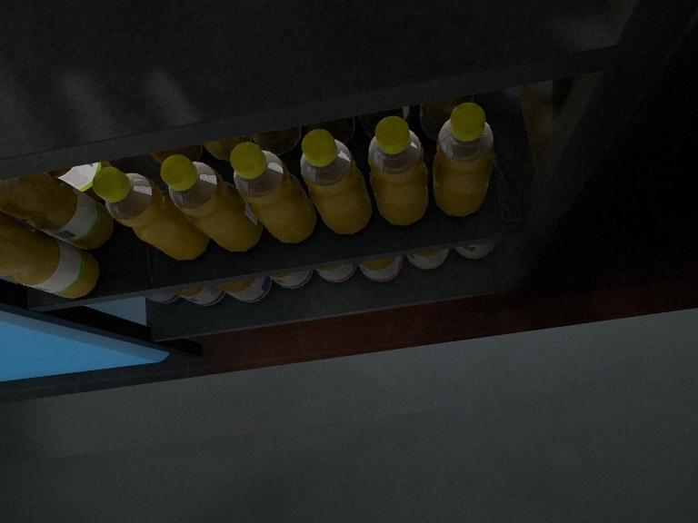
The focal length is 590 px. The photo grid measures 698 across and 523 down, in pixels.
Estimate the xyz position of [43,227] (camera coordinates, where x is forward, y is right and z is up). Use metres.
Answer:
(0.664, -0.347, 0.039)

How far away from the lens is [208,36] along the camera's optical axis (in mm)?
378

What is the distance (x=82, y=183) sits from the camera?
0.72m

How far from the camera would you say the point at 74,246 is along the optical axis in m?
0.72

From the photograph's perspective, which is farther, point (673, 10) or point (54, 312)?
point (54, 312)

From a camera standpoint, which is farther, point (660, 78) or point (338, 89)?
point (660, 78)

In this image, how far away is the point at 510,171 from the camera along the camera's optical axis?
0.71 metres

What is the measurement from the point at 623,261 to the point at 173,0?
2.716 feet

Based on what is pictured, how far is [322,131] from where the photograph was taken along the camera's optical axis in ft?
1.77

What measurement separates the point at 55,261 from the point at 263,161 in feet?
0.95

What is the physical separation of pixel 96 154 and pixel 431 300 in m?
0.74

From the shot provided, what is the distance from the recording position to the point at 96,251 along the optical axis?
75.9 centimetres

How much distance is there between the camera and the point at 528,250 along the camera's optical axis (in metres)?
0.77

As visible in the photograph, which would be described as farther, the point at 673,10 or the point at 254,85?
the point at 254,85

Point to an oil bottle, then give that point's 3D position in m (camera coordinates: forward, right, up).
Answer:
[214, 212], at (0.608, -0.140, 0.050)

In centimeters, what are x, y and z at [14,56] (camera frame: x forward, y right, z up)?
(39.7, -22.7, 13.9)

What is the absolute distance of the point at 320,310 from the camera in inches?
41.97

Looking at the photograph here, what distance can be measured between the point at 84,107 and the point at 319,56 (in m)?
0.16
